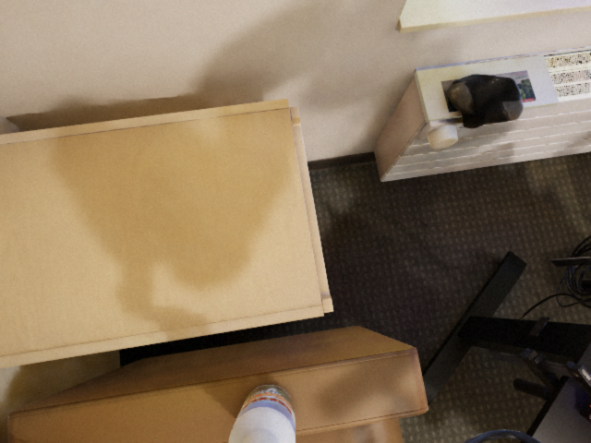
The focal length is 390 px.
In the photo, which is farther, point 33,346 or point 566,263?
point 566,263

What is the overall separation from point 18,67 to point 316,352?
76.4cm

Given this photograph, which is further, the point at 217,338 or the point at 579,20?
the point at 217,338

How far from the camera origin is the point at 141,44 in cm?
67.7

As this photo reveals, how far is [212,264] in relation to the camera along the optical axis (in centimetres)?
65.7

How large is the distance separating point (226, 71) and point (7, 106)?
446 mm

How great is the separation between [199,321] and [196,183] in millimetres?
235

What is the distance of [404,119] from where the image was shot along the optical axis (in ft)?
3.28

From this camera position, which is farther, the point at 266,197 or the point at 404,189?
the point at 404,189

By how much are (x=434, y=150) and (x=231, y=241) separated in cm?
67.0

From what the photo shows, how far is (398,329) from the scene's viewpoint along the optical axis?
1363 mm

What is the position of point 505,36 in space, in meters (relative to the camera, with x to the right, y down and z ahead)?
(0.440, -0.388, 0.823)

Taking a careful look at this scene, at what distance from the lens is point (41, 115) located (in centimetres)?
84.0

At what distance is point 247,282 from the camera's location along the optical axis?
25.70 inches

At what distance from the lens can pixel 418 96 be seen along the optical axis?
35.30 inches

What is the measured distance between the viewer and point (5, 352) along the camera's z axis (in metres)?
0.62

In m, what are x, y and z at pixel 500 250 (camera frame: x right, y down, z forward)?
(0.750, 0.106, 1.433)
